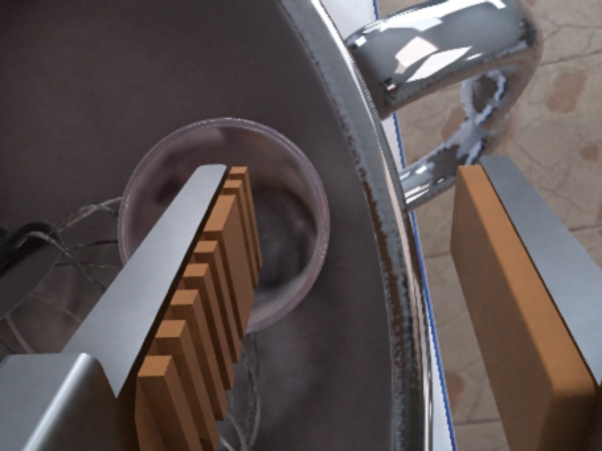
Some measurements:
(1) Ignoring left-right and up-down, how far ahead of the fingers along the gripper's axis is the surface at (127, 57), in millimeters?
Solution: 136
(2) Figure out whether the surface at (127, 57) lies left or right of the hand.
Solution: left
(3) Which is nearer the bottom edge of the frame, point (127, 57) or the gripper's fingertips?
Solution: the gripper's fingertips
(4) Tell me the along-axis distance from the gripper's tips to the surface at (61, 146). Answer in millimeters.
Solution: 147
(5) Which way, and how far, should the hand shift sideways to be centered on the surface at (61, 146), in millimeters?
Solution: left: 129
